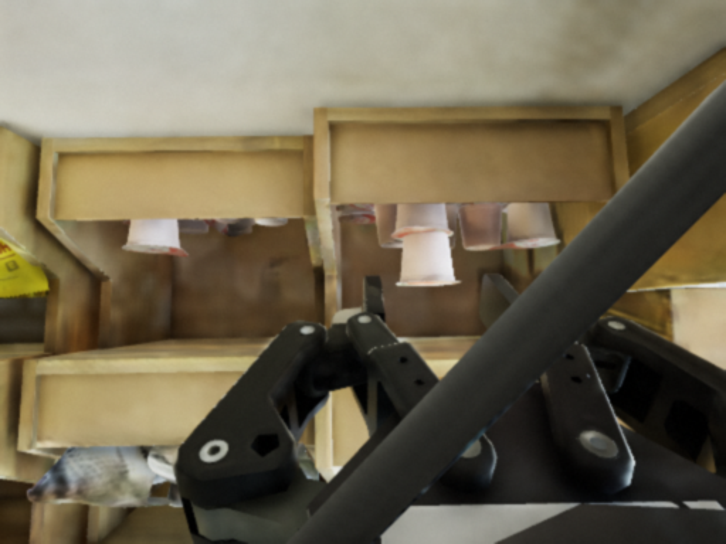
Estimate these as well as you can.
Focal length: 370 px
Give the depth of the surface at (677, 123) relative to the camera. Round it. -> It's about 7 inches away.
Distance of the cream cup near (426, 258) from the lens? Round it. -> Close to 8 inches.
Please tell me whether the surface at (78, 248) or the surface at (342, 119) is farther from the camera. -> That would be the surface at (78, 248).
How far does the sealed cream tub near (538, 227) lie from the point of view of this shot? Round it. -> It's about 9 inches away.
